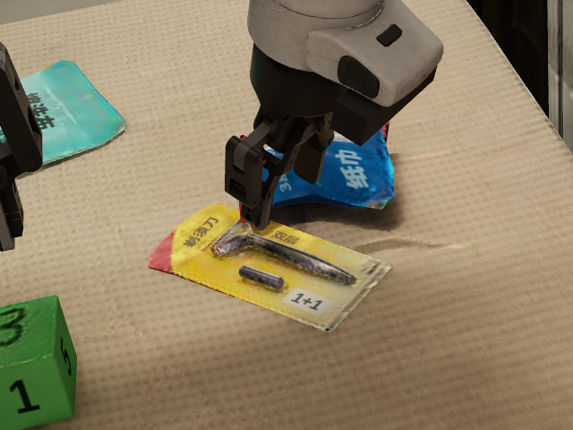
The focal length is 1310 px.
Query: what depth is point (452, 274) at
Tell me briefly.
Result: It's 103.3 cm away.
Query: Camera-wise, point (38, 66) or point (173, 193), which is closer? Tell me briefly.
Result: It looks like point (173, 193) is nearer.
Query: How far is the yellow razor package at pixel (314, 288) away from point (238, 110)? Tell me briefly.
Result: Roughly 28.7 cm.
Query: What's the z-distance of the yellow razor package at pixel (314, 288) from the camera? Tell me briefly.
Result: About 104.0 cm.
